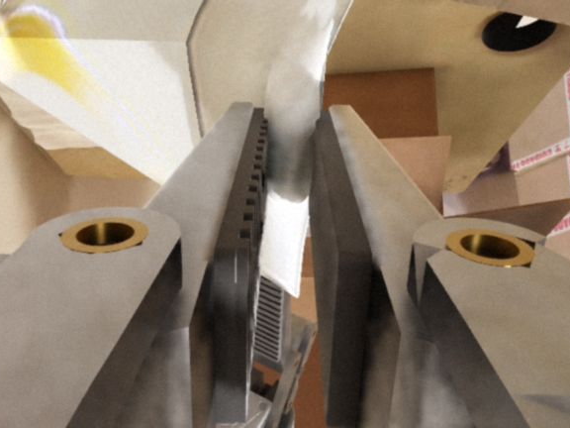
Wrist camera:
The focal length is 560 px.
point (x=565, y=160) depth value (centimeters) = 166.1
sensor-to-point (x=238, y=163) distance (centimeters) = 7.4
point (x=181, y=40) camera depth (centimeters) = 13.9
point (x=208, y=70) depth (centimeters) = 13.0
nearer of point (x=150, y=22) and point (x=380, y=95) = point (x=150, y=22)
